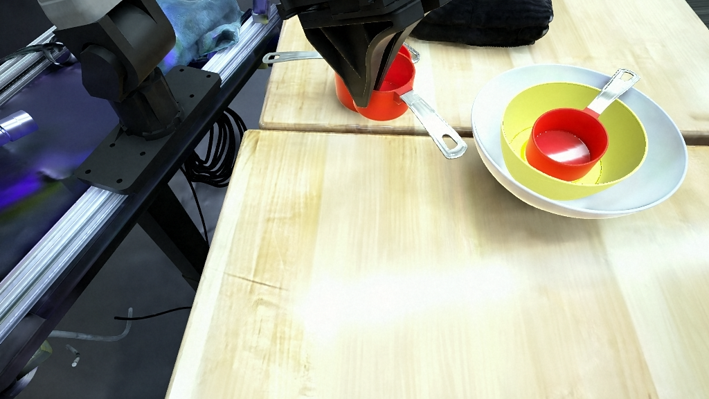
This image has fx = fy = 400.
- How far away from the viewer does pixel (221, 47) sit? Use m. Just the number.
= 0.558
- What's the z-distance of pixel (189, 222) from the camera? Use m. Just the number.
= 0.724
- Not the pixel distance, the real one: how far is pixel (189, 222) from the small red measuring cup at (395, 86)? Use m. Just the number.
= 0.516
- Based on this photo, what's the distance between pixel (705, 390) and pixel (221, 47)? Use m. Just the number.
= 0.627
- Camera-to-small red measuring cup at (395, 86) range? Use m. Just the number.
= 0.363
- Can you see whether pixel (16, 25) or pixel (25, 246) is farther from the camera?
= pixel (16, 25)
